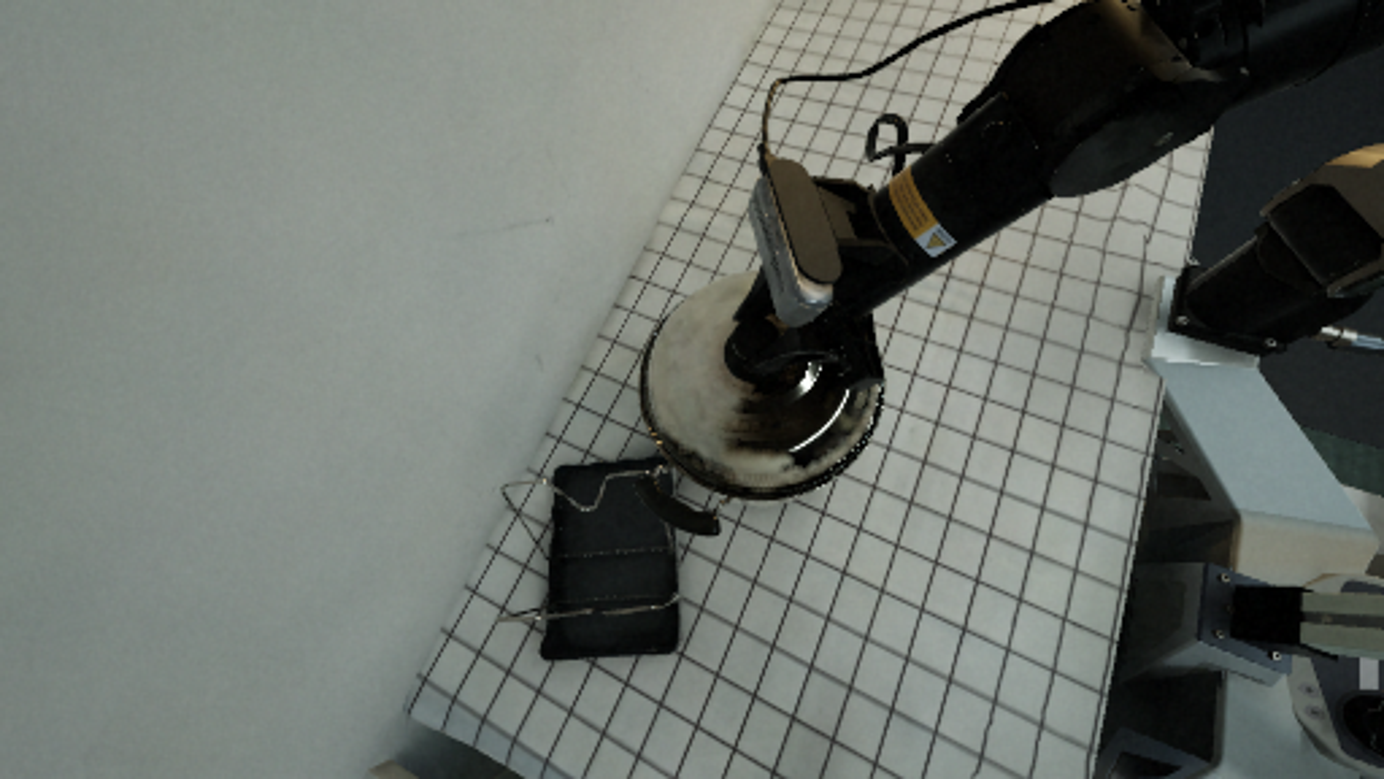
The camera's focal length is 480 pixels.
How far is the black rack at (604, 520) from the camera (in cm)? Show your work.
Physical span ≈ 20.2 cm
Opposite edges: (580, 465), (591, 659)
Apparent span = sqrt((591 - 580)^2 + (659 - 465)^2) = 194 px
Depth = focal length * physical span / apparent span = 480 * 20.2 / 194 = 50.0 cm
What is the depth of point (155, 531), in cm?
25.7
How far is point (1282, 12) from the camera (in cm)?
17.5
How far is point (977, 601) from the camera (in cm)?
47.1
